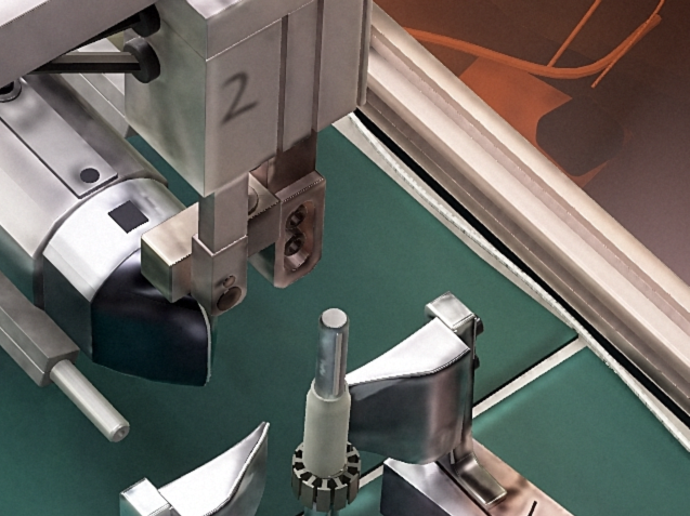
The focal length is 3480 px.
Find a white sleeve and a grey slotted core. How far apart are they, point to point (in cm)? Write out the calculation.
White sleeve: pixel (319, 441), depth ≈ 87.0 cm
Grey slotted core: pixel (319, 486), depth ≈ 88.5 cm
Gap in the image plane ≈ 1.1 cm
Depth gap = 88.5 − 87.0 = 1.5 cm
Total distance = √(gap in the image plane² + depth gap²) = √(1.1² + 1.5²) = 1.9 cm
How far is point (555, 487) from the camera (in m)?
1.02
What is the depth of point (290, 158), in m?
0.81
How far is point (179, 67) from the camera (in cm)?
74.5
